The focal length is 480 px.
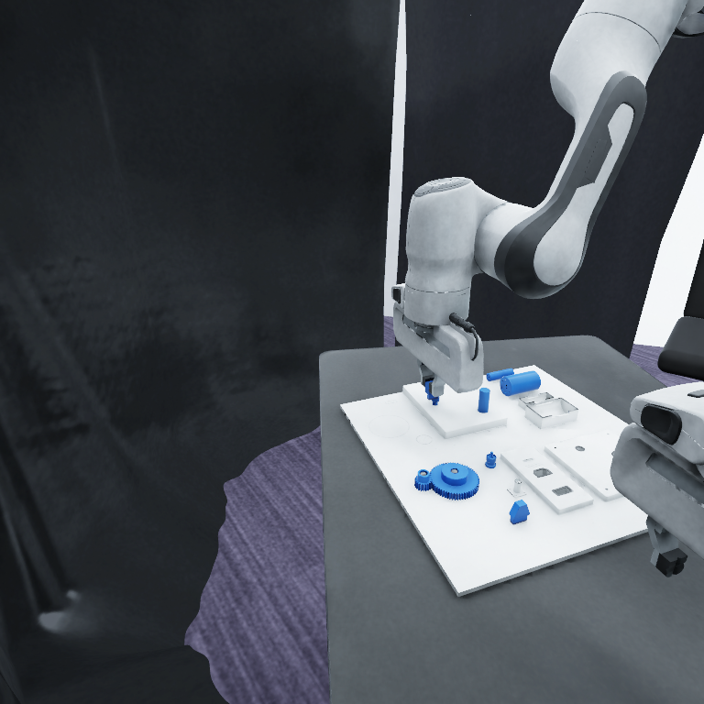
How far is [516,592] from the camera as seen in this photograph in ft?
1.574

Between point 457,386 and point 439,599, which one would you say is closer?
point 439,599

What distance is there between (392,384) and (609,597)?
477 millimetres

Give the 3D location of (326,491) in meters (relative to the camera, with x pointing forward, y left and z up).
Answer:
(0.623, 0.032, -0.180)

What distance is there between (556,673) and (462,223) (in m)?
0.464

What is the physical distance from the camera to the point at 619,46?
533mm

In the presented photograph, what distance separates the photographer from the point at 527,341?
1031 millimetres

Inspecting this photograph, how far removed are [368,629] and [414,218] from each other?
453mm

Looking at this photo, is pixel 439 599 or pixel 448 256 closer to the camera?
pixel 439 599

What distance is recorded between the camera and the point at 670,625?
0.443 metres

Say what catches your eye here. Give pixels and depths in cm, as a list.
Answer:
- large blue battery cylinder (520,383): 79.8 cm
- large blue disc gear (469,482): 60.4 cm

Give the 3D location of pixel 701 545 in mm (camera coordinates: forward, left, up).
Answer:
(328, -237, -131)

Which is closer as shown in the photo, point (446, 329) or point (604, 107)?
point (604, 107)

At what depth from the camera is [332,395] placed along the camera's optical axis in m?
0.848

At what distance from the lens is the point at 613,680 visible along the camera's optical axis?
15.80 inches

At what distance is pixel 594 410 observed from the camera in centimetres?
76.3

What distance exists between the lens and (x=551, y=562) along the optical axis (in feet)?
1.654

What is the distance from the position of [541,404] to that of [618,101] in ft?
1.383
